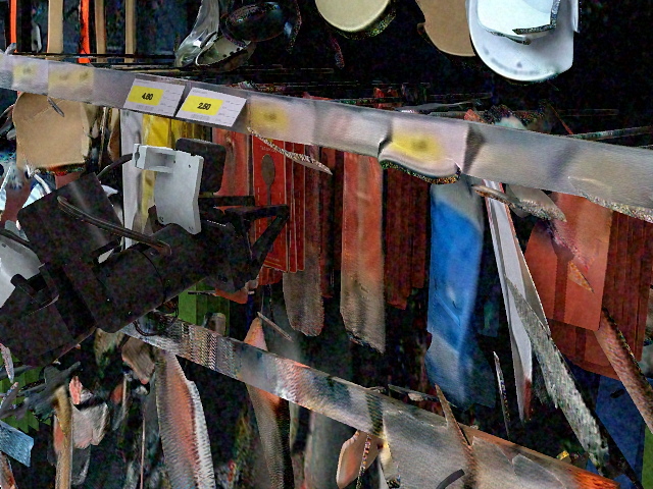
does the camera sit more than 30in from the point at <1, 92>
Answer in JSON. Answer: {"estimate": true}
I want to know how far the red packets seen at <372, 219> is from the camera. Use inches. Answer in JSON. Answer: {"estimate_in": 38.5}
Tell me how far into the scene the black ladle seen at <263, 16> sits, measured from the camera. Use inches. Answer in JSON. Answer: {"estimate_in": 36.9}
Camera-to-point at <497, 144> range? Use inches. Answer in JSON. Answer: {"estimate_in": 29.0}
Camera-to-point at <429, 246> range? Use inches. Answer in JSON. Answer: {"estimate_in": 47.0}
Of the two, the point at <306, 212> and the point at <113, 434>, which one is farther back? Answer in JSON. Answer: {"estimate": "point at <113, 434>"}
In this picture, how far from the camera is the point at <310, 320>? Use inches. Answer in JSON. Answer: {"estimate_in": 41.6}
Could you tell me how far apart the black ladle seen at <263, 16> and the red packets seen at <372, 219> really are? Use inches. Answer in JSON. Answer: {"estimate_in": 8.2}
